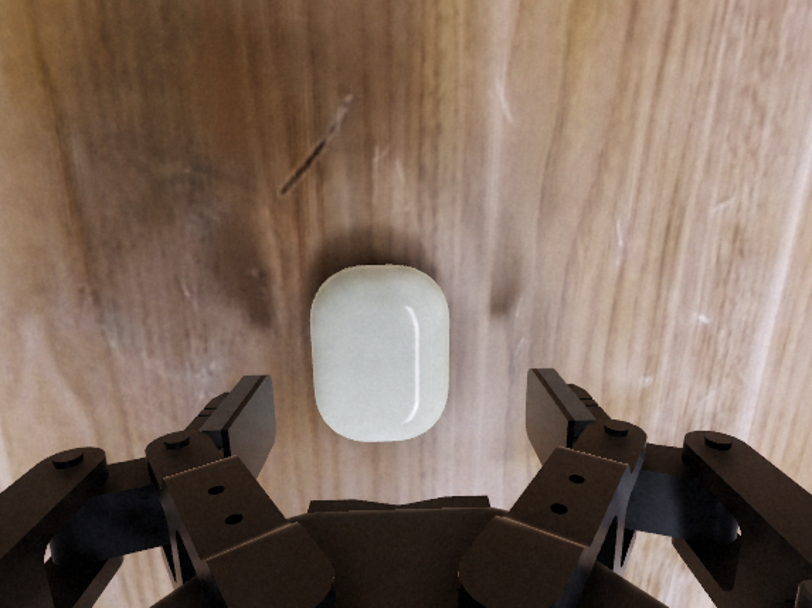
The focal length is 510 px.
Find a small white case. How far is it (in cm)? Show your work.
Pixel: (406, 394)
Endpoints: (379, 265), (379, 440)
Size in pixels = 440 − 265 = 175 px
Real size ≈ 5.8 cm
Depth = focal length × real size ÷ size in pixels = 510 × 5.8 ÷ 175 = 16.9 cm
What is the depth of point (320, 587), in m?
0.057
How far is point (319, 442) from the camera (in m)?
0.191
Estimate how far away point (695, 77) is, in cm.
16.4
